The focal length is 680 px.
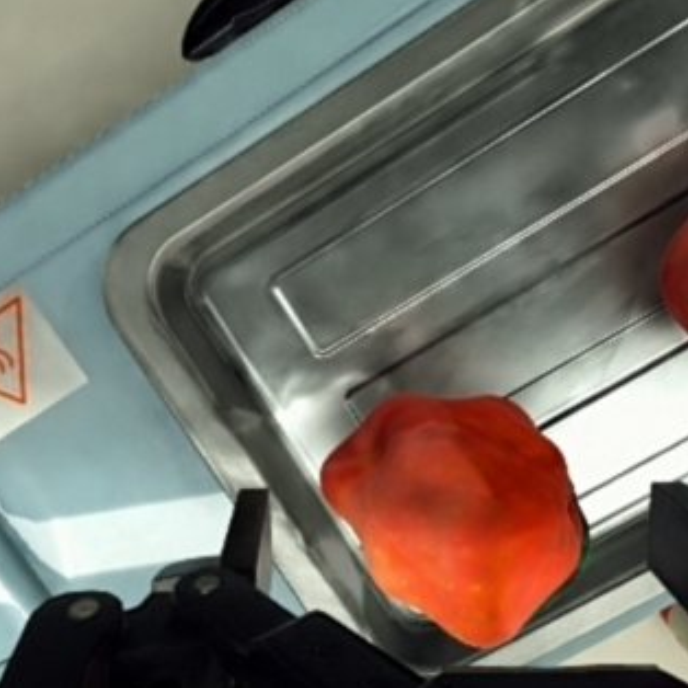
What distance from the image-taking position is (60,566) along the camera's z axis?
177 mm

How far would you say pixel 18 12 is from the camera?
334 millimetres

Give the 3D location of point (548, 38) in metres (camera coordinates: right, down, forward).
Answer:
(0.048, -0.073, 0.164)

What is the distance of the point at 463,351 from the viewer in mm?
178

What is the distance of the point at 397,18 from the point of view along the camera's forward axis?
0.503 feet

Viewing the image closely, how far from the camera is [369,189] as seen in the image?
0.169 meters

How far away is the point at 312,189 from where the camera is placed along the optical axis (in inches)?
6.66

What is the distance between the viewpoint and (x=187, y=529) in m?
0.176

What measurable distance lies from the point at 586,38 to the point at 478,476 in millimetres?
107

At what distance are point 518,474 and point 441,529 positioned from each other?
19 millimetres

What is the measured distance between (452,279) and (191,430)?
0.250 feet

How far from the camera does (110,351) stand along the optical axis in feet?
0.546

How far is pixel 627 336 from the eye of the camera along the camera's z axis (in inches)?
7.04

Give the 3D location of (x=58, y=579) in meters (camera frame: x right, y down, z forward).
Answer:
(-0.077, 0.063, 0.178)

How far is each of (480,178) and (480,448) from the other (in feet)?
0.226

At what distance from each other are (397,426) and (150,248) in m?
0.072

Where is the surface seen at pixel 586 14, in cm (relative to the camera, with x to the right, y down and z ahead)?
(5.7, -7.9, 16.3)
